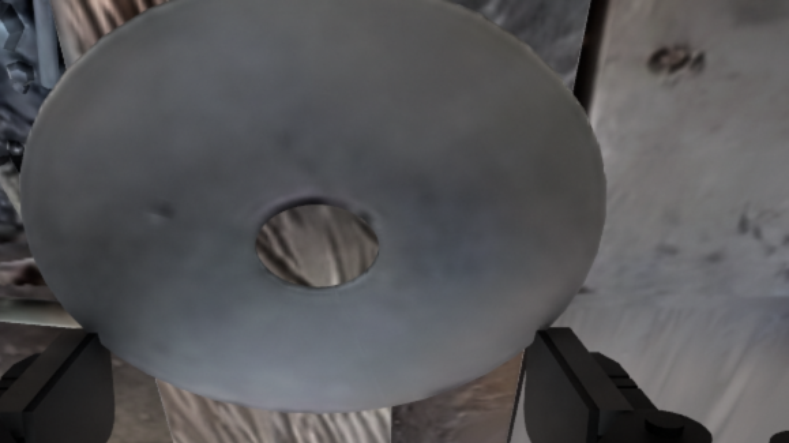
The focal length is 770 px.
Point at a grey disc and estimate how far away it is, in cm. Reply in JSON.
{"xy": [237, 126], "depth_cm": 10.9}
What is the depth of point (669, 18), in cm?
25.7
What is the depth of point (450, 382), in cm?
15.2
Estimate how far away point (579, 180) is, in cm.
11.7
